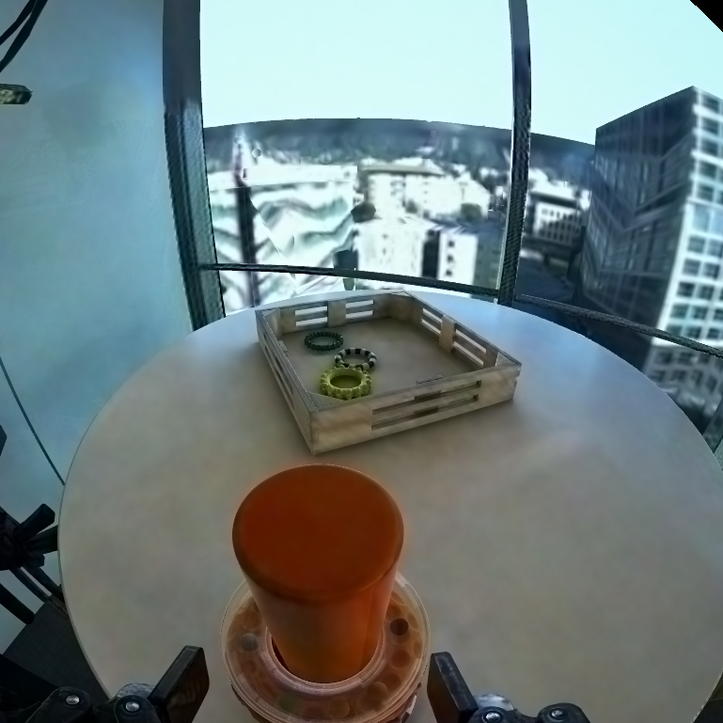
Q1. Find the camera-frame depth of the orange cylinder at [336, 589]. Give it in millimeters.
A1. 61 mm

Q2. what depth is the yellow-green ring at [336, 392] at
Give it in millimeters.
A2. 447 mm

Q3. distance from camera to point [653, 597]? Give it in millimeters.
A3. 203 mm

